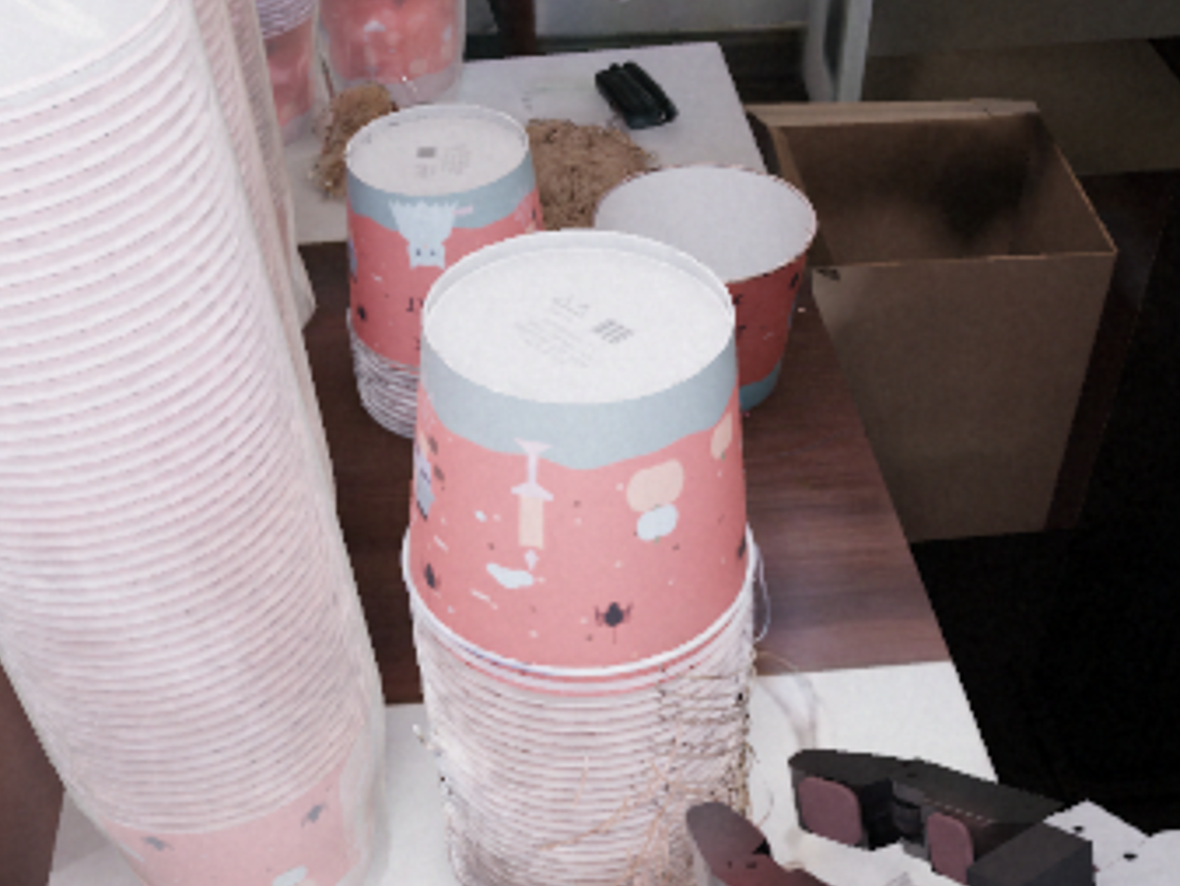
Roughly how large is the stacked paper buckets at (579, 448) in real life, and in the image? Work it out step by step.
Real span ≈ 20.0 cm
Edges: (579, 232), (579, 675)
Apparent span = 675 - 232 = 443 px
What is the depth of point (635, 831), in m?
0.735
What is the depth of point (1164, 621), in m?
1.151
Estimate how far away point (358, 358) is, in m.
1.130
